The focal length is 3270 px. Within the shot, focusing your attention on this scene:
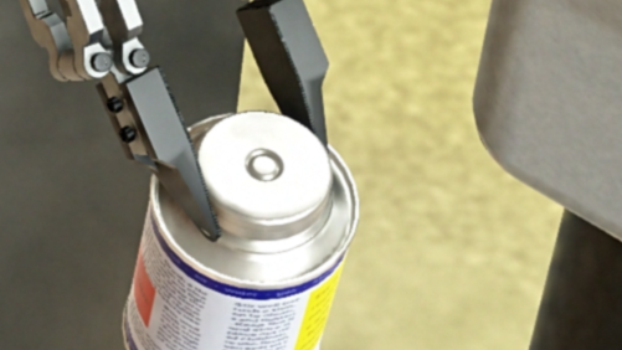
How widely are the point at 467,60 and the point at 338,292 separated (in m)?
0.281

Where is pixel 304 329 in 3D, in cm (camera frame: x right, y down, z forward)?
(-0.2, 5.0, 105.3)

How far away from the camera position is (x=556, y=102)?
1.386 metres

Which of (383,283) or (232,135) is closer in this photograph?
(232,135)

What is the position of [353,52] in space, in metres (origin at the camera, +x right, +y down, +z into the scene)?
(0.036, -0.105, 2.816)

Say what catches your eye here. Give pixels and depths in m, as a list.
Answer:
- white label can (246, 349): 1.048 m

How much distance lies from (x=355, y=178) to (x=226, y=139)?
170.6 cm

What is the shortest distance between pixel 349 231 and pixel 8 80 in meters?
1.071

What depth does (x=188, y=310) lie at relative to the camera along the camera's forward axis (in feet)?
3.408

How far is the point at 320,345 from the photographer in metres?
2.618

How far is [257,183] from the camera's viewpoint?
1.017 m

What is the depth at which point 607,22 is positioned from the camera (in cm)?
133.2

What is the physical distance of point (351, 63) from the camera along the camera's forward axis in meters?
2.807

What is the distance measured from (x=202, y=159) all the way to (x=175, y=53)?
107.8 centimetres

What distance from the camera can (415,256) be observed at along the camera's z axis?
105.65 inches

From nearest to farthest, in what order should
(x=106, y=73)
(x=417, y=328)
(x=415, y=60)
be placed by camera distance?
(x=106, y=73), (x=417, y=328), (x=415, y=60)

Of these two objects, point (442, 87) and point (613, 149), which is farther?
point (442, 87)

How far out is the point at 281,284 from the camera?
3.339 feet
